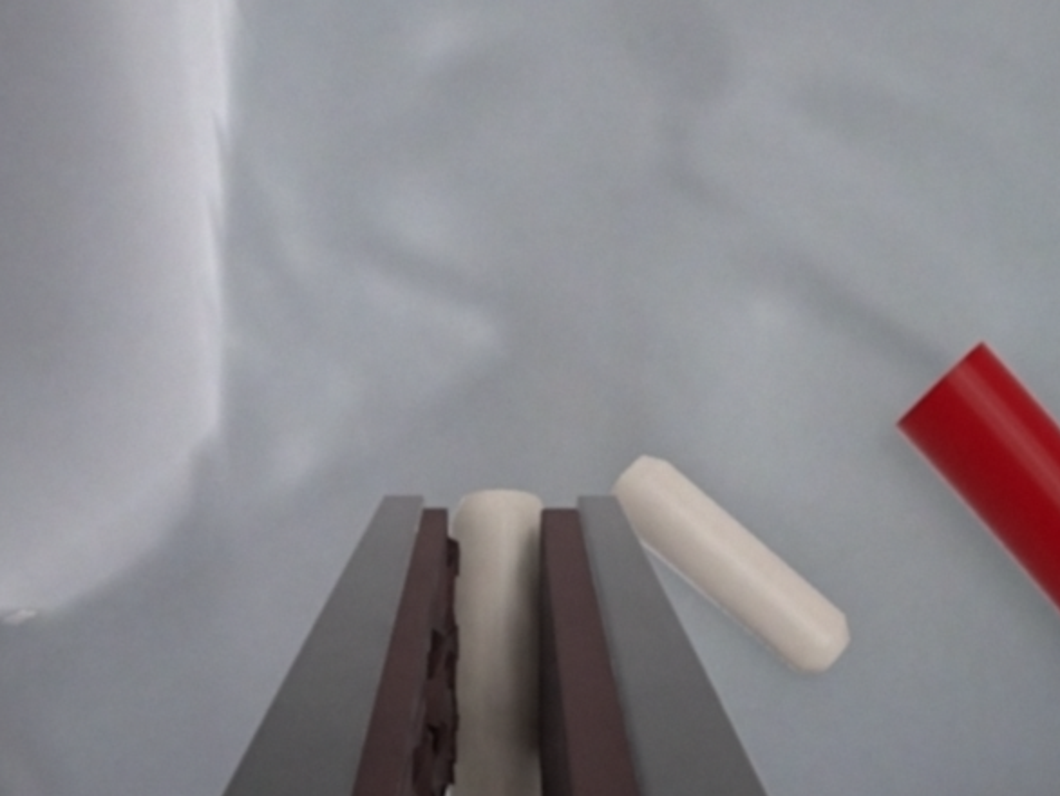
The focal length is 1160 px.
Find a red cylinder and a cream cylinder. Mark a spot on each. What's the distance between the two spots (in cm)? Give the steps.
Red cylinder: pixel (972, 456), depth ≈ 12.8 cm
Cream cylinder: pixel (666, 521), depth ≈ 13.0 cm
Difference in the image plane ≈ 3.7 cm
Depth difference = 13.0 - 12.8 = 0.2 cm
Straight-line distance = √(difference in the image plane² + depth difference²) = √(3.7² + 0.2²) = 3.7 cm
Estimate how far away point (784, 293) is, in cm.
14.6
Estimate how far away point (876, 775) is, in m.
0.13
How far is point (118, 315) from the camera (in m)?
0.06
